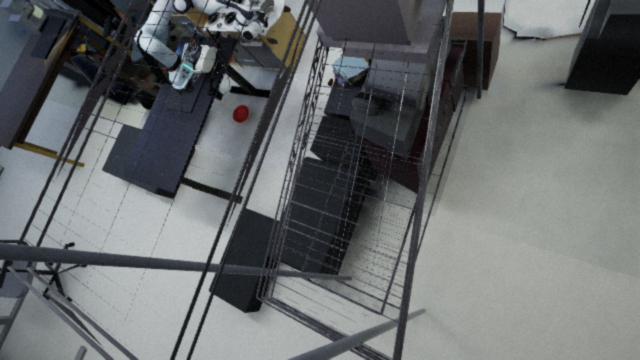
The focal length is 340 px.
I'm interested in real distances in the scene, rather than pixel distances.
Q1. Pixel (483,75) to pixel (206,94), how far?
A1. 191cm.

Q2. What's the as-the-crow-flies distance from pixel (405,199) to pixel (250,38)?
A2. 156cm.

Q3. Range to pixel (368,244)?
A3. 239cm.

